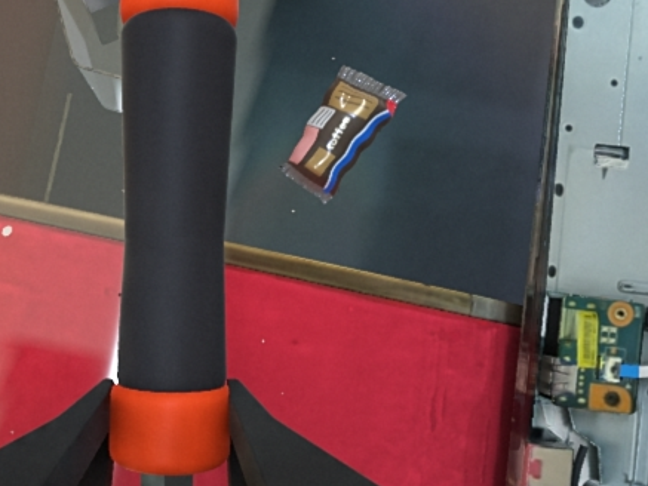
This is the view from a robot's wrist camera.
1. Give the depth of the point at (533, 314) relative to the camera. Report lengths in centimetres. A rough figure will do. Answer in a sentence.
The distance from the camera to the point at (533, 314) is 24 cm.
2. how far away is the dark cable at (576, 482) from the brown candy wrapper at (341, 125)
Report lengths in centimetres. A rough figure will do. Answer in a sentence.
Going straight from the brown candy wrapper at (341, 125) to the dark cable at (576, 482) covers 14 cm.
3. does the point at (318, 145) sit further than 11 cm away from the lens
Yes
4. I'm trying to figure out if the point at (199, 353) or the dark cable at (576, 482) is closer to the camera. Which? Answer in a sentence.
In the comparison between the point at (199, 353) and the dark cable at (576, 482), the closer to the camera is the point at (199, 353).
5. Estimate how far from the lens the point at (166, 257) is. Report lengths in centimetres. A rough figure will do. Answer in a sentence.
From the viewpoint of this photo, the point at (166, 257) is 14 cm away.
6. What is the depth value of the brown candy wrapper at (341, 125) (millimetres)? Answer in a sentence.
Looking through the camera, the brown candy wrapper at (341, 125) is about 227 mm away.
